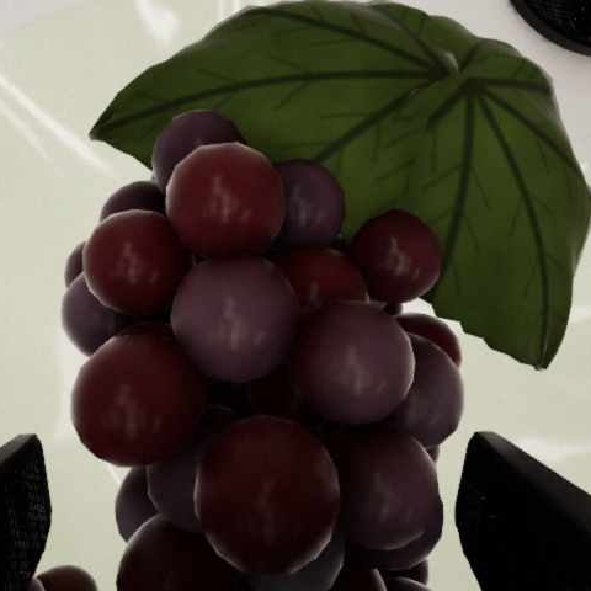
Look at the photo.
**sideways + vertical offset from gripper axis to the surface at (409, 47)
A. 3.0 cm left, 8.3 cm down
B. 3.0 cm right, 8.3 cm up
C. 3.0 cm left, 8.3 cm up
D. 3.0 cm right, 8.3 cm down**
B

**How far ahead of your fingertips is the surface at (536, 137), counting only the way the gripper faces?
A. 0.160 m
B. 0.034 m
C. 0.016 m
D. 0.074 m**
C

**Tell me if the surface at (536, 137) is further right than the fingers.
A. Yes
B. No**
A

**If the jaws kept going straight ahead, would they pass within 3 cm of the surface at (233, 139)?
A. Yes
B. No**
B

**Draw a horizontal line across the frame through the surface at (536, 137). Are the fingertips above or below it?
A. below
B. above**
A

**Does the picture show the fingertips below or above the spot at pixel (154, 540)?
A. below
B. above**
B

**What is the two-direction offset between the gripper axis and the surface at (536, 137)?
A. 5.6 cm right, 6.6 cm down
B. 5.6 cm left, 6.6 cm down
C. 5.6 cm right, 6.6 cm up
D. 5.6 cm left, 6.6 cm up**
C

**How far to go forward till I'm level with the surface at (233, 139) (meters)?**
0.009 m

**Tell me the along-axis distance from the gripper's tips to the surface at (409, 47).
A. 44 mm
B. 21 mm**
B

